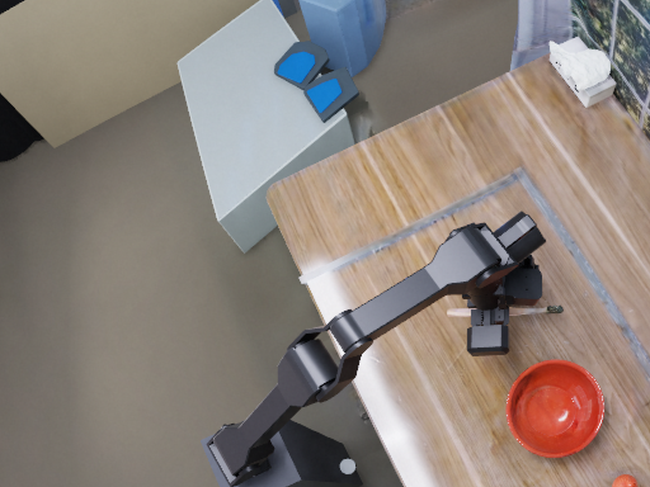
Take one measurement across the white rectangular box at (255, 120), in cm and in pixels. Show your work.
Actual span ≈ 53.1 cm
Edges: (202, 164), (328, 62)
Span in the image = √((328 − 202)² + (164 − 62)²) = 162 px
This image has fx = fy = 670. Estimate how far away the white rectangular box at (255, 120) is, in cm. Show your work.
Depth = focal length × actual span / span in the image = 670 × 53.1 / 162 = 219.6 cm
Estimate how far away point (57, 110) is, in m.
2.399
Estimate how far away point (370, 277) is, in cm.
120.3
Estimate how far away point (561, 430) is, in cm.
101.5
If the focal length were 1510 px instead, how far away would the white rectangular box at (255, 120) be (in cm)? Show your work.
Depth = focal length × actual span / span in the image = 1510 × 53.1 / 162 = 494.9 cm
